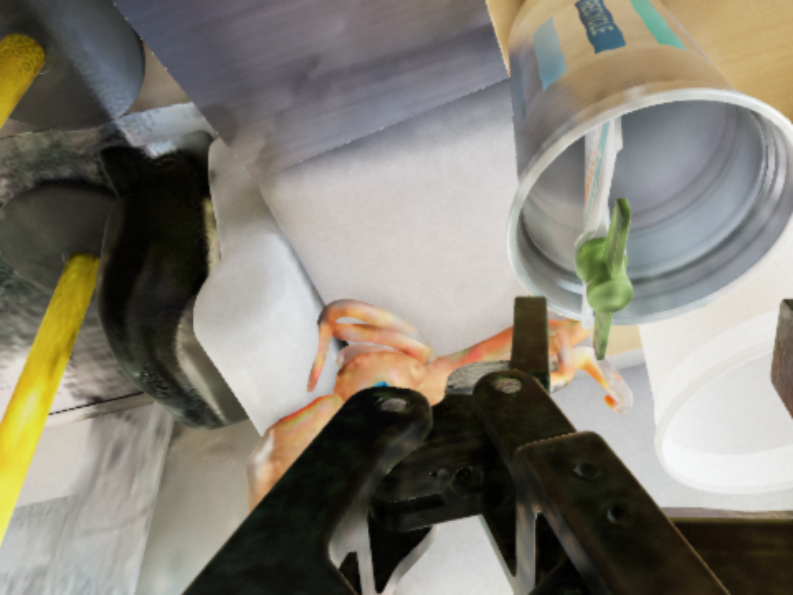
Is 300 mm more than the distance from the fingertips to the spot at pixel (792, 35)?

Yep.

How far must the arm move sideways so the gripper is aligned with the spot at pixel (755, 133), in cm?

4.6 cm to the right.

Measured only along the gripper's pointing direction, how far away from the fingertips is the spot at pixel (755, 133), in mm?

99 mm.

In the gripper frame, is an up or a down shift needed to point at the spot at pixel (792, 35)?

Up.

